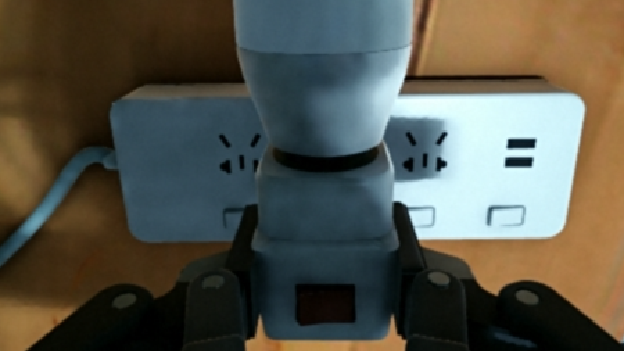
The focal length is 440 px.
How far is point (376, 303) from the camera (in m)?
0.122
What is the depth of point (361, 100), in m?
0.108
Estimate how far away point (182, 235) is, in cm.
21.3
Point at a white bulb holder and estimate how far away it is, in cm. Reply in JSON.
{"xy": [321, 242], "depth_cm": 11.8}
